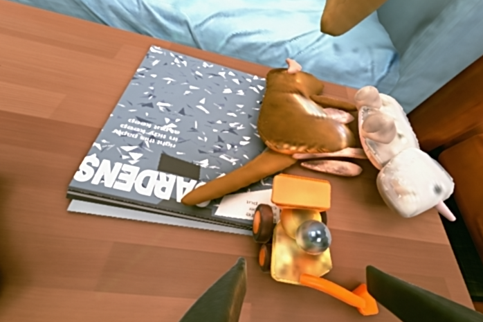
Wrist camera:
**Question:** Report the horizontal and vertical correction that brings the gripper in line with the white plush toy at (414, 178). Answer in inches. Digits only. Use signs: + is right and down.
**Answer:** (5.9, -3.1)

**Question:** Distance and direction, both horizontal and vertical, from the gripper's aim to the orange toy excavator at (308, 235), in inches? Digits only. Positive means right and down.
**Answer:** (0.3, -1.0)

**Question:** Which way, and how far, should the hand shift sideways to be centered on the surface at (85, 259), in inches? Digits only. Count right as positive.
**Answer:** -7.9

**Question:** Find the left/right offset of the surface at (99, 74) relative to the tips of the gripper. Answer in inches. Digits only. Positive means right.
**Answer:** -10.6

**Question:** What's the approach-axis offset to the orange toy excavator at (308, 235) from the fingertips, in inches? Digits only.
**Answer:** 0.6

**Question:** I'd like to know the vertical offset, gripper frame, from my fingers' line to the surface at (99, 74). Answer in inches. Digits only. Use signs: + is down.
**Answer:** -9.3

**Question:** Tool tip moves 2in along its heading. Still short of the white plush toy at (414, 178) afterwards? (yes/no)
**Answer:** yes

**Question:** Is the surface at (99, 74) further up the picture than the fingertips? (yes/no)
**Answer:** yes

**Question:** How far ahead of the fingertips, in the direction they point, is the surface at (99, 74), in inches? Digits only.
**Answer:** 4.2

